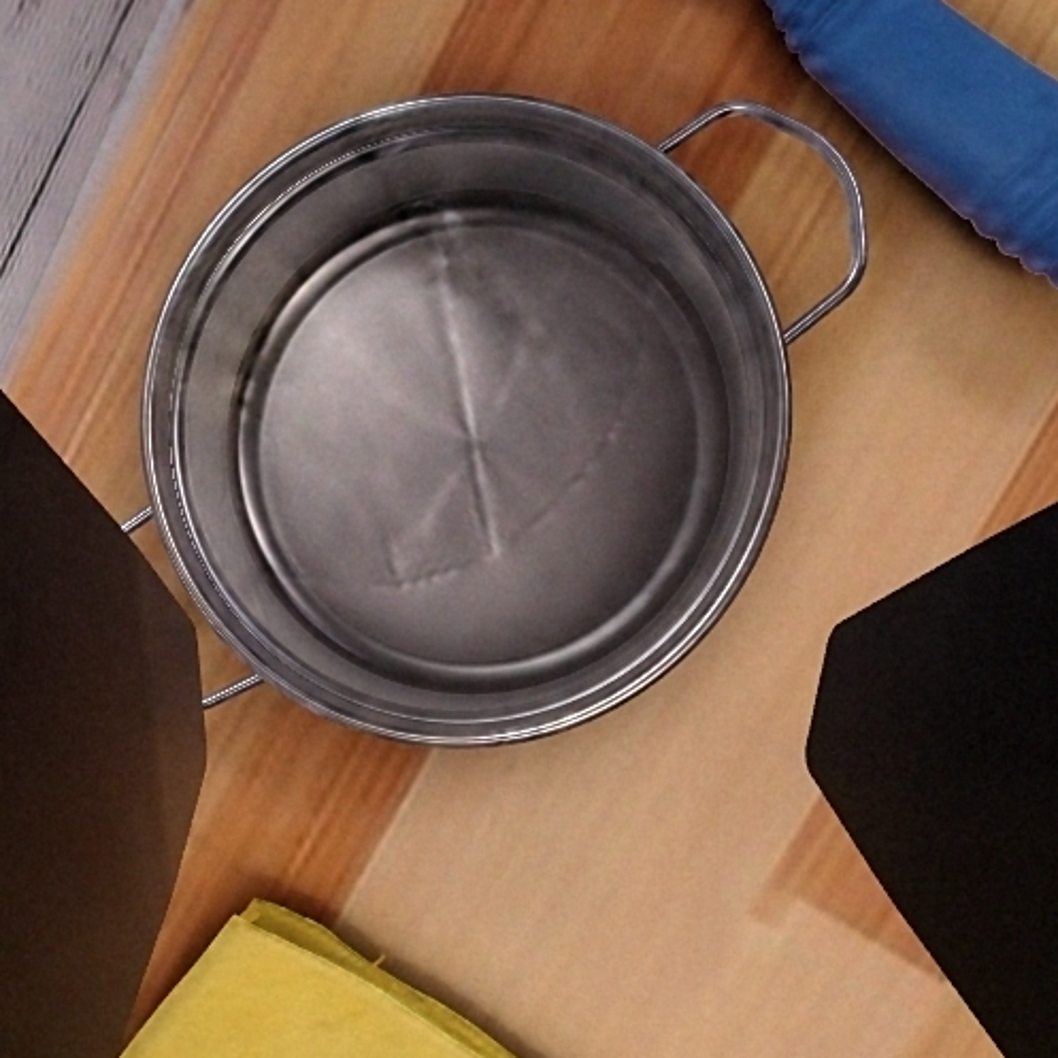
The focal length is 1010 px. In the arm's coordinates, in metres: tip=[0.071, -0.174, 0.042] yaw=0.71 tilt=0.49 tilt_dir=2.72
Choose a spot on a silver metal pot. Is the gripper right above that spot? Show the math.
Silver metal pot: pixel (401, 397)
Where the gripper would land: (569, 622)
Error right in the picture ≈ -0.029 m
Error up in the picture ≈ 0.041 m
Picture right, in the arm's axes = (cos(yaw), sin(yaw)) = (cos(0.71), sin(0.71)) = (0.758, 0.652)
Picture up, in the arm's axes = (-sin(yaw), cos(yaw)) = (-0.652, 0.758)
Move = error right × picture right + error up × picture up = -0.029 × (0.758, 0.652) + 0.041 × (-0.652, 0.758) = (-0.049, 0.012) m
Target = tip + move = (0.071, -0.174) + (-0.049, 0.012) = (0.022, -0.162) m
Distance to move = √((-0.049)² + 0.012²) = 0.050 m
Lined up (within 0.02 m)? 0.050 ≥ 0.02, so no
